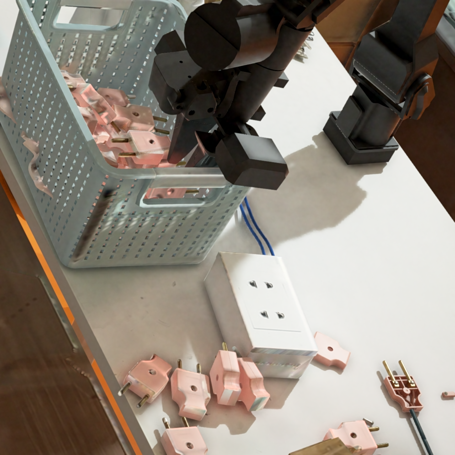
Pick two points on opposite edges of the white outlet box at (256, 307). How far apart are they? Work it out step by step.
Real size ≈ 13.1 cm
Edges: (234, 252), (284, 377)
Size in pixels = √((284 − 234)² + (377 − 252)²) = 135 px
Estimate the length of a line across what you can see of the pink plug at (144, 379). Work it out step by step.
Real size ≈ 3.3 cm
Edges: (130, 370), (161, 391)
Size in pixels = √((161 − 130)² + (391 − 370)²) = 37 px
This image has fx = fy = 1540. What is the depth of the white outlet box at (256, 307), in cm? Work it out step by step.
Depth = focal length × real size ÷ size in pixels = 1540 × 13.1 ÷ 135 = 149.4 cm
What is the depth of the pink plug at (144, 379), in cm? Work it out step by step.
Depth = focal length × real size ÷ size in pixels = 1540 × 3.3 ÷ 37 = 137.4 cm
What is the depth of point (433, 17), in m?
1.594
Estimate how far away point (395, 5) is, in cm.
296.6
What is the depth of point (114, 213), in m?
1.390
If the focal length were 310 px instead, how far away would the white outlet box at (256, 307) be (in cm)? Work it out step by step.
Depth = focal length × real size ÷ size in pixels = 310 × 13.1 ÷ 135 = 30.1 cm
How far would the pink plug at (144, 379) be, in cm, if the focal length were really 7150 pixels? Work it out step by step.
Depth = focal length × real size ÷ size in pixels = 7150 × 3.3 ÷ 37 = 637.7 cm
